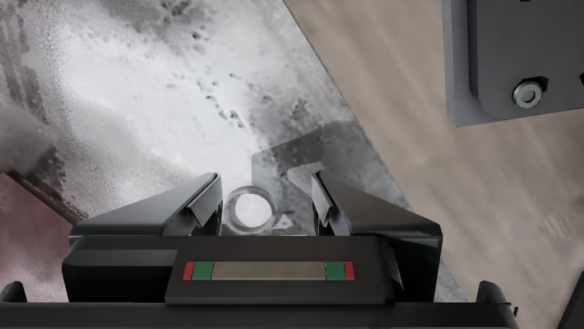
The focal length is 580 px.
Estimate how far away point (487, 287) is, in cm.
11.2
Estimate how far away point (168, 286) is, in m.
0.109
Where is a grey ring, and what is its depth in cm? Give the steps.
Position in the image: (236, 193)
Endpoints: (223, 210), (275, 210)
Apparent size = 275 - 223 = 52 px
Actual size: about 2.1 cm
Depth = focal length * actual size / apparent size = 580 * 2.1 / 52 = 23.4 cm
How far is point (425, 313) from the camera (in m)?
0.105
